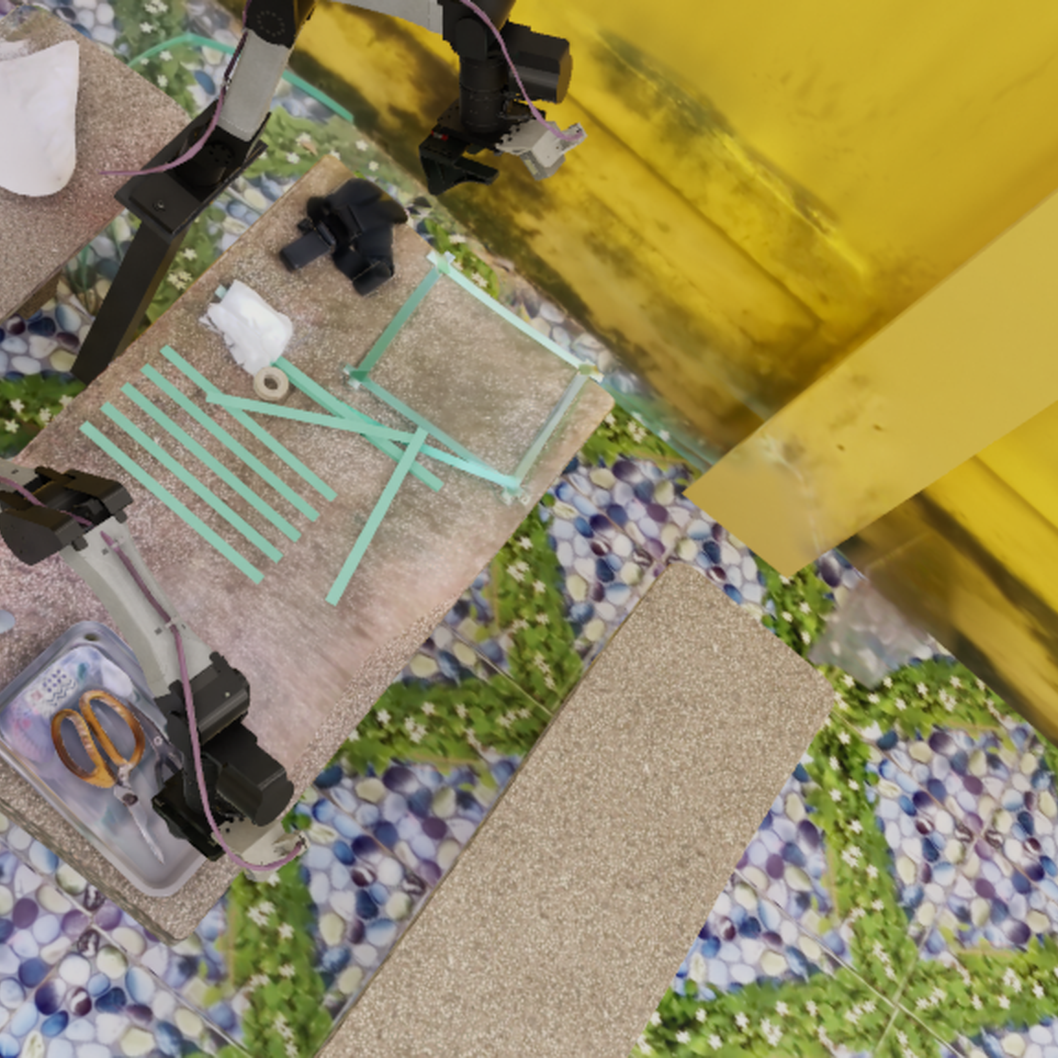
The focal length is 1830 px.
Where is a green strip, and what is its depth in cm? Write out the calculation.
Position in the image: (213, 461)
Edges: (123, 385), (298, 538)
Size in the image = sqrt((298 - 123)^2 + (538 - 385)^2) = 232 px
Physical size: about 29.1 cm
Distance = focal length * physical size / size in the image = 1830 * 29.1 / 232 = 229.5 cm
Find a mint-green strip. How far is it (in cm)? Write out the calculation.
Position in the image: (123, 425)
Edges: (103, 404), (279, 558)
Size in the image = sqrt((279 - 103)^2 + (558 - 404)^2) = 234 px
Physical size: about 29.1 cm
Distance = focal length * physical size / size in the image = 1830 * 29.1 / 234 = 227.6 cm
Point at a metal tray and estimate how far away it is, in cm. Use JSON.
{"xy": [114, 832], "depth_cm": 208.2}
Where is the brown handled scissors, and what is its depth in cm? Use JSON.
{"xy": [136, 810], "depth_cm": 209.0}
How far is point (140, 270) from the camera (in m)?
2.662
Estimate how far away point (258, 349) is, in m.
2.389
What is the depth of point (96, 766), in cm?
209.3
